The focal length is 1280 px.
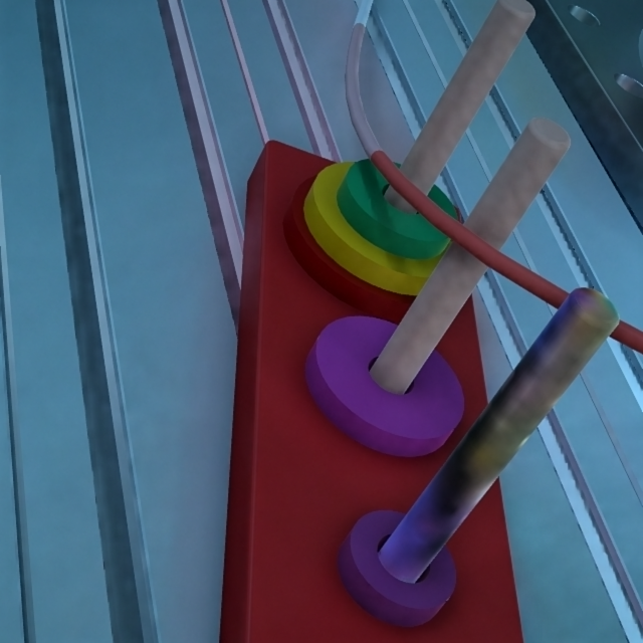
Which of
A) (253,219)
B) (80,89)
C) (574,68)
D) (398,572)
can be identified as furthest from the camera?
(574,68)

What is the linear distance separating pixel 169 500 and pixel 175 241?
0.083m

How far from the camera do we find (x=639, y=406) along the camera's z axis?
0.351m

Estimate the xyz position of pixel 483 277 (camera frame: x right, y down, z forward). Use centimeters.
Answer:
(4.8, -1.3, 37.8)

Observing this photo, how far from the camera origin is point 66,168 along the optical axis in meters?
0.336

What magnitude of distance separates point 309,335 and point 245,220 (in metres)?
0.056

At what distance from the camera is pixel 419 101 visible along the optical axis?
42.5cm

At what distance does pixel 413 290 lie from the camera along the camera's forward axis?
30.5 centimetres

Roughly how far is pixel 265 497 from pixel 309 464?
0.050 feet

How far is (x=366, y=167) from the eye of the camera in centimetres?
31.5

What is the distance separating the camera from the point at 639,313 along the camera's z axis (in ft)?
1.266

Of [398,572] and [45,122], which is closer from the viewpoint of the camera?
[398,572]

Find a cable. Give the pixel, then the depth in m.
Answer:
(550, 294), 0.231 m

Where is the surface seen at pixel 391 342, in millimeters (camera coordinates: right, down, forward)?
(15, 4, 274)

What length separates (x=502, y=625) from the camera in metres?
0.250

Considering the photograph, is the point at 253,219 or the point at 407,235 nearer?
the point at 407,235

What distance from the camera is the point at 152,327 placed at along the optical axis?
11.51 inches

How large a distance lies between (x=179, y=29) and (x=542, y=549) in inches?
8.24
